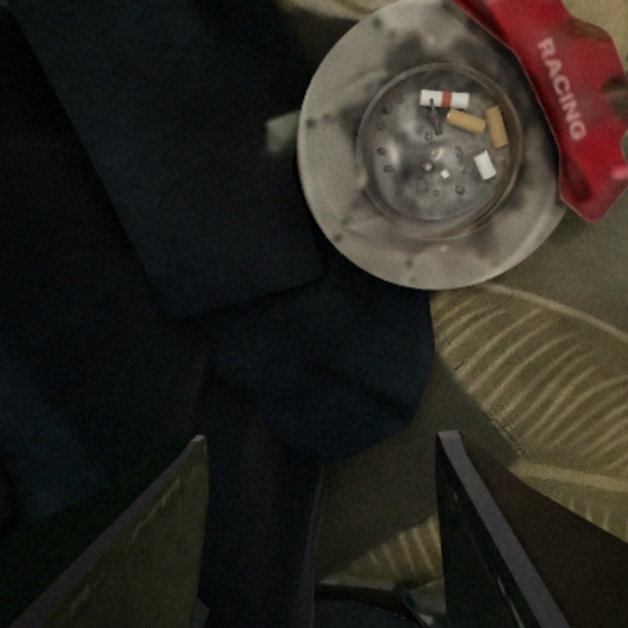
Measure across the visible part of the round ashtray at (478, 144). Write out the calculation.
Physical size ≈ 15.6 cm
Endpoints: (296, 144), (621, 144)
Size in the image = 621 - 296 = 325 px
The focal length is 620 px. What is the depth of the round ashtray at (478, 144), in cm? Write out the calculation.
Depth = focal length × physical size / size in the image = 620 × 15.6 / 325 = 29.8 cm
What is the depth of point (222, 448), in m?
0.298
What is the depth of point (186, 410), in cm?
28.5
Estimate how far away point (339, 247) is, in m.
0.327
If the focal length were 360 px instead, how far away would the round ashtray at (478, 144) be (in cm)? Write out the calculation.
Depth = focal length × physical size / size in the image = 360 × 15.6 / 325 = 17.3 cm
